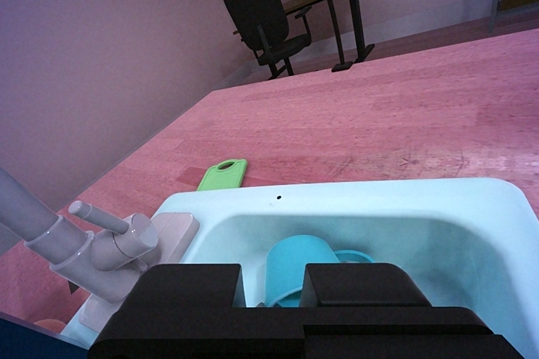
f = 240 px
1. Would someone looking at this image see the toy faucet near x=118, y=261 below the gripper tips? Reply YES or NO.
NO
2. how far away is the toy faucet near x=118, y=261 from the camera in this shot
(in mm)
140
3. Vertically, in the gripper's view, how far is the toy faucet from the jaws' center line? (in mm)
up: 31
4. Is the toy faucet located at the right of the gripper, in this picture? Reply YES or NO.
NO
